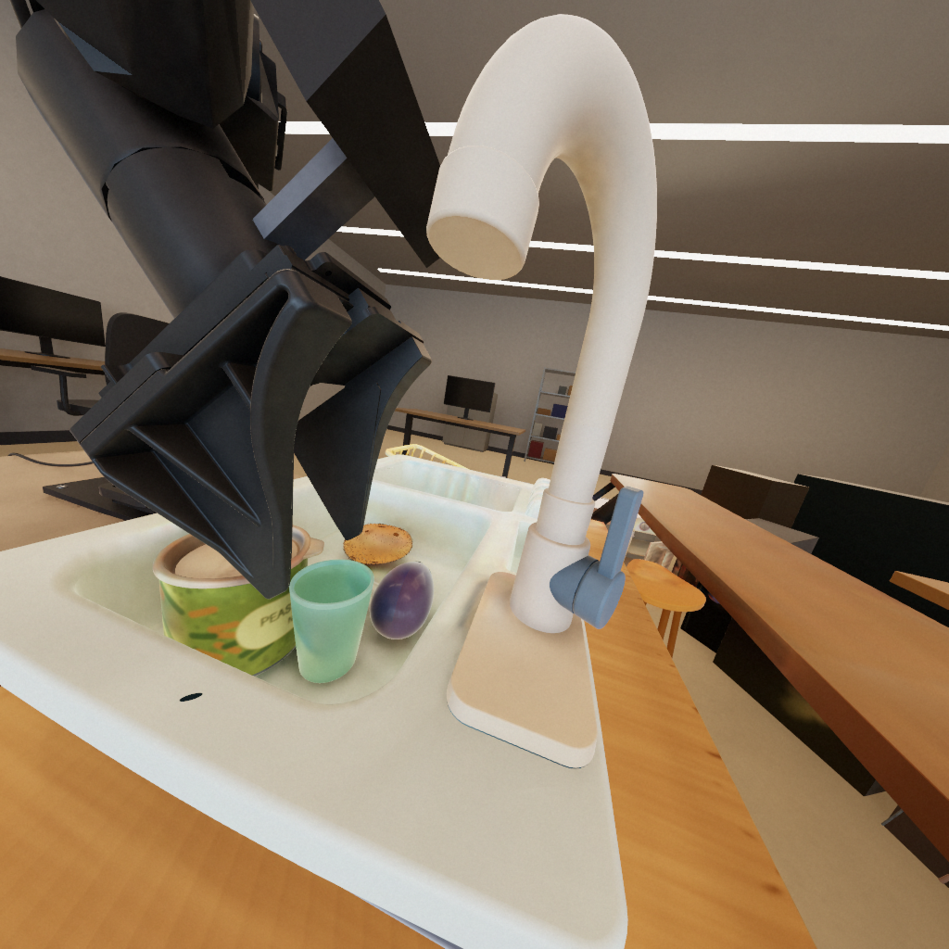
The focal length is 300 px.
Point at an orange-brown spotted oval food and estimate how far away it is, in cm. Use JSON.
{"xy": [373, 542], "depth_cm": 25.1}
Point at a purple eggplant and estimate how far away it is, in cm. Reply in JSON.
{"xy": [401, 612], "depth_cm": 17.7}
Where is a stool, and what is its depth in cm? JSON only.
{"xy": [651, 575], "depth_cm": 105.4}
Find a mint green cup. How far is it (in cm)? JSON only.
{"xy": [338, 614], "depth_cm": 14.3}
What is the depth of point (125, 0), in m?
0.07
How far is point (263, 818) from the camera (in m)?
0.07
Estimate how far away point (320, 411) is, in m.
0.17
